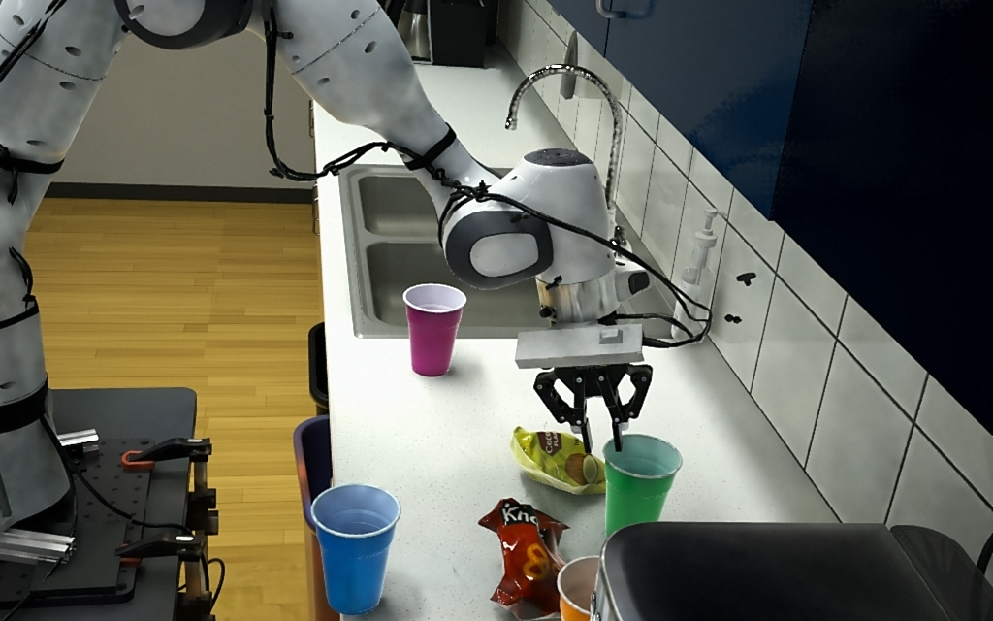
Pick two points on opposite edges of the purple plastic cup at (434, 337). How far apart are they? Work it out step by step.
Actual size: about 13.9 cm
Opposite edges: (434, 284), (434, 377)
Size in the image = 377 - 284 = 93 px
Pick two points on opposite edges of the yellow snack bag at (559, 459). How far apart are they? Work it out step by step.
Actual size: about 7.1 cm
Opposite edges: (551, 486), (568, 433)
Size in the image = sqrt((568 - 551)^2 + (486 - 433)^2) = 56 px
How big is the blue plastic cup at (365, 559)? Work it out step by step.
Actual size: about 13.5 cm
Opposite edges: (351, 483), (374, 608)
Size in the image = sqrt((374 - 351)^2 + (608 - 483)^2) = 127 px
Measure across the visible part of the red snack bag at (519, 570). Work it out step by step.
Actual size: about 12.6 cm
Opposite edges: (515, 615), (526, 503)
Size in the image = sqrt((526 - 515)^2 + (615 - 503)^2) = 113 px
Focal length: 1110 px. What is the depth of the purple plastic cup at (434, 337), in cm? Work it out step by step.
Distance from the camera = focal length * actual size / size in the image = 1110 * 13.9 / 93 = 165.9 cm
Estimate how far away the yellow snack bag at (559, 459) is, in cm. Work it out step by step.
Distance from the camera = focal length * actual size / size in the image = 1110 * 7.1 / 56 = 140.7 cm
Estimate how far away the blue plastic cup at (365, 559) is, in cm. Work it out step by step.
Distance from the camera = focal length * actual size / size in the image = 1110 * 13.5 / 127 = 118.0 cm
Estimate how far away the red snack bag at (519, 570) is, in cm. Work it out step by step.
Distance from the camera = focal length * actual size / size in the image = 1110 * 12.6 / 113 = 123.8 cm
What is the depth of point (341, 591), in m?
1.164
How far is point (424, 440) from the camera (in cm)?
150.2
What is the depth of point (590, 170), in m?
1.145
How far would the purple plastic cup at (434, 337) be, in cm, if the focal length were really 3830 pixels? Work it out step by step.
Distance from the camera = focal length * actual size / size in the image = 3830 * 13.9 / 93 = 572.4 cm
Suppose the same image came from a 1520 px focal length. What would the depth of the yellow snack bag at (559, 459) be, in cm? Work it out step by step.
Distance from the camera = focal length * actual size / size in the image = 1520 * 7.1 / 56 = 192.7 cm
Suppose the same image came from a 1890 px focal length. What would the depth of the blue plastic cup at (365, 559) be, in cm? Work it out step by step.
Distance from the camera = focal length * actual size / size in the image = 1890 * 13.5 / 127 = 200.9 cm
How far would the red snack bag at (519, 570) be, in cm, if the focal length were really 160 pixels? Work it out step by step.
Distance from the camera = focal length * actual size / size in the image = 160 * 12.6 / 113 = 17.8 cm
